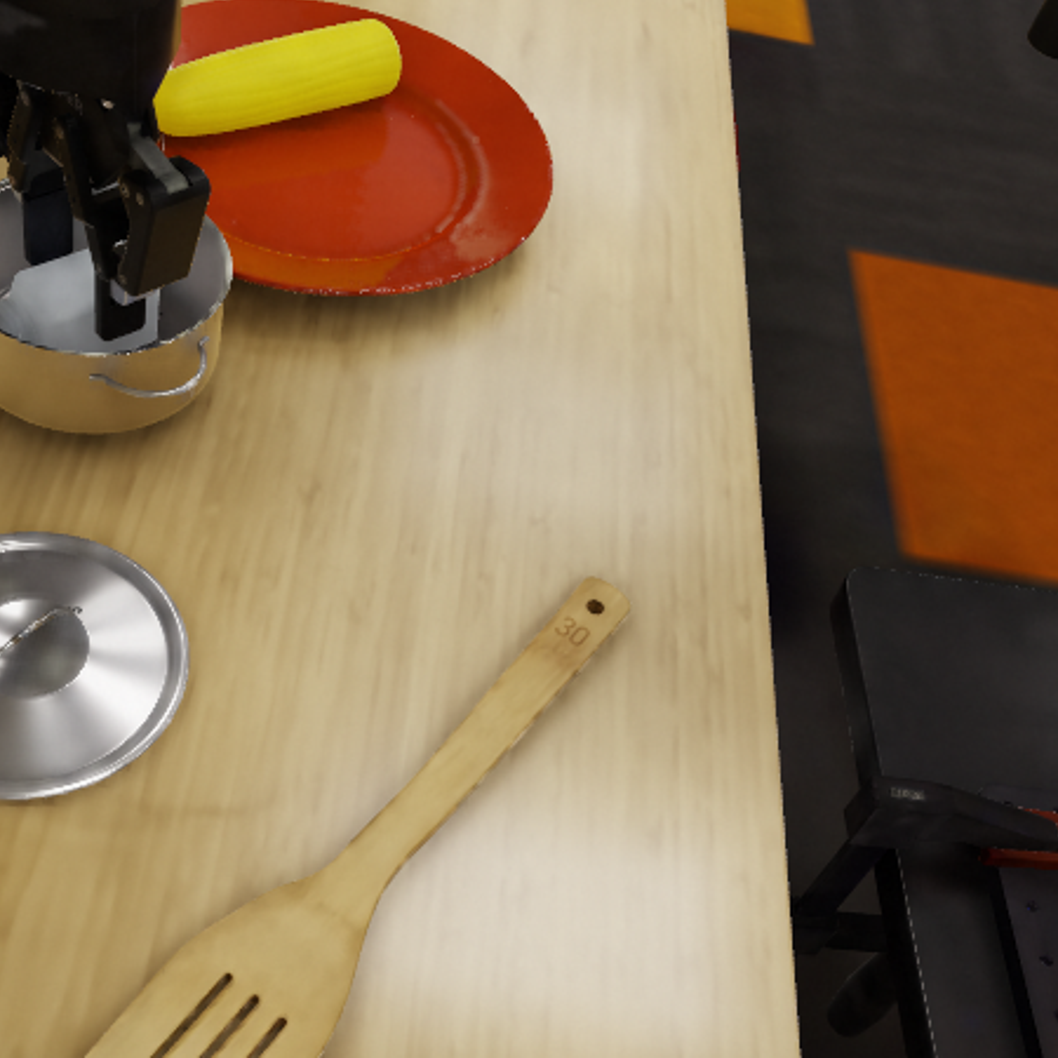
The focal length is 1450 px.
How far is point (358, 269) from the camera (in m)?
0.71
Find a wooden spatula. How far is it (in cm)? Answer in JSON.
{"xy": [302, 981], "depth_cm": 48.5}
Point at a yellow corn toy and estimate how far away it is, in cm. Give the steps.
Position in the image: (337, 55)
Edges: (267, 40), (286, 119)
Size in pixels = √((286 - 267)² + (119 - 40)²) = 81 px
Actual size ≈ 4.2 cm
Distance from the camera = focal length × actual size / size in pixels = 1450 × 4.2 / 81 = 75.2 cm
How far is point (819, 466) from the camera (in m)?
1.91
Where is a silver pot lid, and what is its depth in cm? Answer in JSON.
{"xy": [83, 650], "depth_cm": 55.4}
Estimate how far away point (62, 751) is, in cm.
53.0
